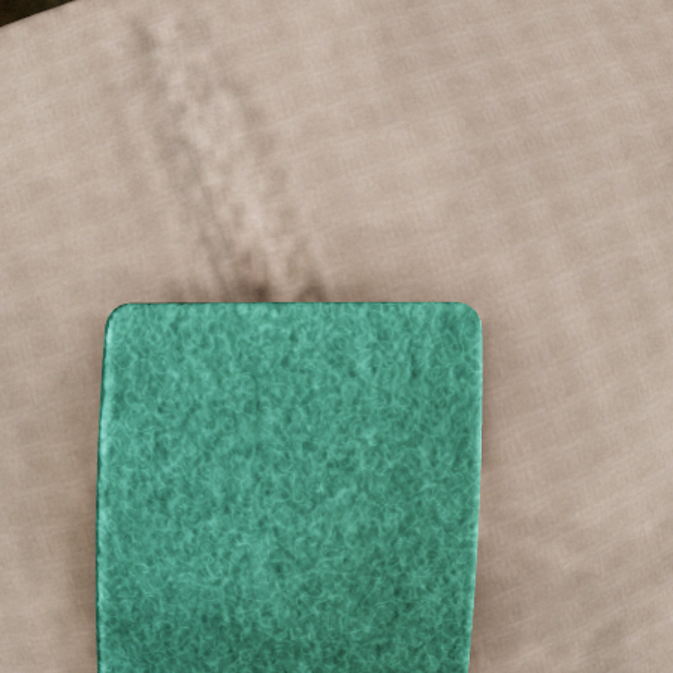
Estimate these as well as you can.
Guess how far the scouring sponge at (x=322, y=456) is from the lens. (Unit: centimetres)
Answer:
9.1 centimetres
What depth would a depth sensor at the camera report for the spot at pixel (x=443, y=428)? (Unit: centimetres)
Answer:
9.2 centimetres
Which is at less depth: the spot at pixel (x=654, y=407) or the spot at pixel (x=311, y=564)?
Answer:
The spot at pixel (x=311, y=564)
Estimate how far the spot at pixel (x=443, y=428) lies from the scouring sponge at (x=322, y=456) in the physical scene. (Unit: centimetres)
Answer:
1.8 centimetres
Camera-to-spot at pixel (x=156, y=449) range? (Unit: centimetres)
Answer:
8.9 centimetres
